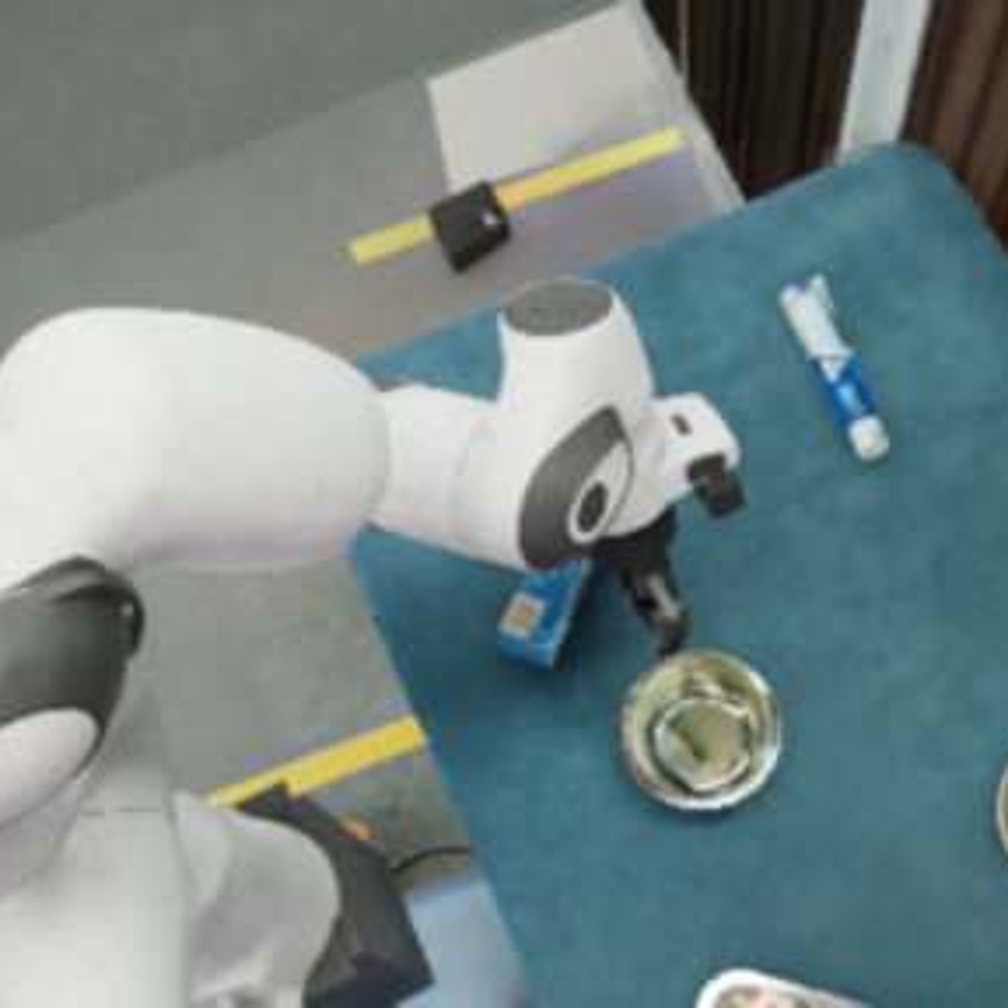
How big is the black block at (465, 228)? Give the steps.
Actual span ≈ 11.6 cm
Opposite edges: (438, 242), (503, 210)
Span in the image = √((503 - 438)² + (242 - 210)²) = 72 px
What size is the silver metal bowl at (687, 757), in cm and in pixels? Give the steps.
Actual span ≈ 12.9 cm
Opposite edges: (620, 729), (780, 729)
Span in the image = 780 - 620 = 160 px
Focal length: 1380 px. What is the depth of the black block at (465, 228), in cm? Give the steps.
Distance from the camera = focal length × actual span / span in the image = 1380 × 11.6 / 72 = 222.3 cm
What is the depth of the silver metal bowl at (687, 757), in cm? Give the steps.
Distance from the camera = focal length × actual span / span in the image = 1380 × 12.9 / 160 = 111.3 cm
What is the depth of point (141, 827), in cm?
77.3
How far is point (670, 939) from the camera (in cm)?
108.6
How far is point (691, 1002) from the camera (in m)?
1.07
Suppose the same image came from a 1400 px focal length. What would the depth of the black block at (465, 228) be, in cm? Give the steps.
Distance from the camera = focal length × actual span / span in the image = 1400 × 11.6 / 72 = 225.6 cm
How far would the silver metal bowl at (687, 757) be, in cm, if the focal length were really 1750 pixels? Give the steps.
Distance from the camera = focal length × actual span / span in the image = 1750 × 12.9 / 160 = 141.1 cm
